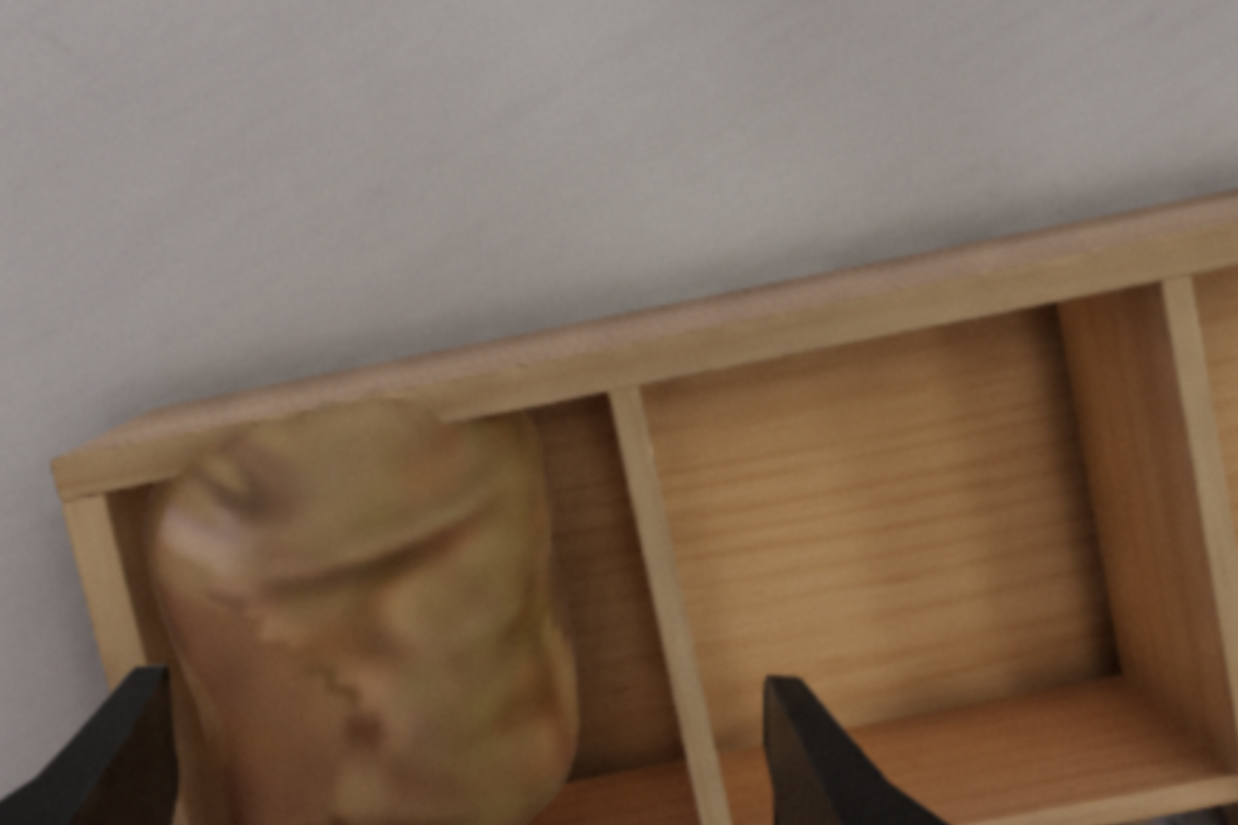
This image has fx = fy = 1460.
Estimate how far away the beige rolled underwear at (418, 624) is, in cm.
22.3
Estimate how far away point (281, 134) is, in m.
0.245
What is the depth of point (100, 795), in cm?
13.5
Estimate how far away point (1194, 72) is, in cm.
24.4
